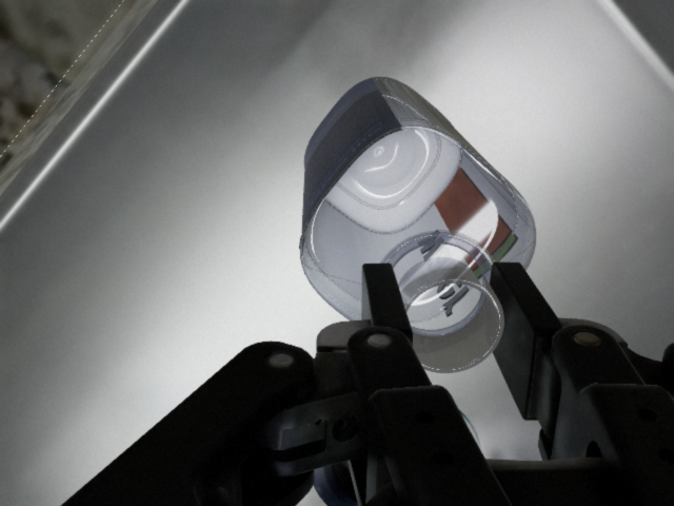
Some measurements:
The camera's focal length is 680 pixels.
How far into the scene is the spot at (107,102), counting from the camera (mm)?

approx. 358mm

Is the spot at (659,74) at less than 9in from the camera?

no

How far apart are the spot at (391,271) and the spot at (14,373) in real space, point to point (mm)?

approx. 343mm

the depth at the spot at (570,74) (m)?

approx. 0.358m

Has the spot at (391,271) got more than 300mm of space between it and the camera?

no

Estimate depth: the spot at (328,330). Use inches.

approx. 5.5in

